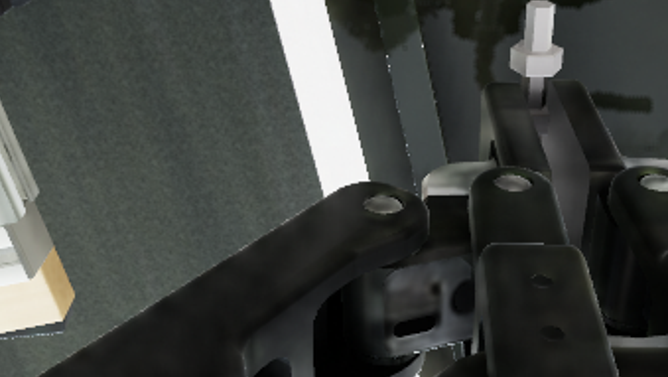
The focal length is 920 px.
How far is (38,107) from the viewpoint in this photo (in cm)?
127.9

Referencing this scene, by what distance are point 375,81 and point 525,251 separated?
115mm

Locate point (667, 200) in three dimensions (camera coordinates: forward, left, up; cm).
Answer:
(12.0, -4.4, -0.2)

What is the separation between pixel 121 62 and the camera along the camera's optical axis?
1242 millimetres

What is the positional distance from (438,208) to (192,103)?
1159 millimetres

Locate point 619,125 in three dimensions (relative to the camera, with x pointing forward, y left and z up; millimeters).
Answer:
(214, -68, 15)

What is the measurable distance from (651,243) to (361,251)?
0.04 metres

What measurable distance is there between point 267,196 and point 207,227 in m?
0.10

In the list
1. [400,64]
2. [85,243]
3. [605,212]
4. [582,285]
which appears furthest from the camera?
[85,243]

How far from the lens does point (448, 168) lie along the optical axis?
14.2 centimetres

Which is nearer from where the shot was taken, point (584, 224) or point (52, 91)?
point (584, 224)

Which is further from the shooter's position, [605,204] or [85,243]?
[85,243]

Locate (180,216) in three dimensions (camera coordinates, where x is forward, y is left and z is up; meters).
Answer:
(1.350, 0.223, -0.040)

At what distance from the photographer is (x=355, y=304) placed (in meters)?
0.12

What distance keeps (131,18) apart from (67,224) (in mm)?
336

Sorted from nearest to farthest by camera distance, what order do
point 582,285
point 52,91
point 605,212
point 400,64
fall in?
1. point 582,285
2. point 605,212
3. point 400,64
4. point 52,91

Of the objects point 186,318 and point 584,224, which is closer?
point 186,318

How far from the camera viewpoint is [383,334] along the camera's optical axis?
0.12 meters

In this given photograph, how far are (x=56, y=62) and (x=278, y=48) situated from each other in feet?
0.98

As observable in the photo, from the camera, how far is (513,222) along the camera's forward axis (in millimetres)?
116

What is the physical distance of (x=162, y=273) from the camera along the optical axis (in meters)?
1.40

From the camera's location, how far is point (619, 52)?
0.21 metres

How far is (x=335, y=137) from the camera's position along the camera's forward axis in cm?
51.9
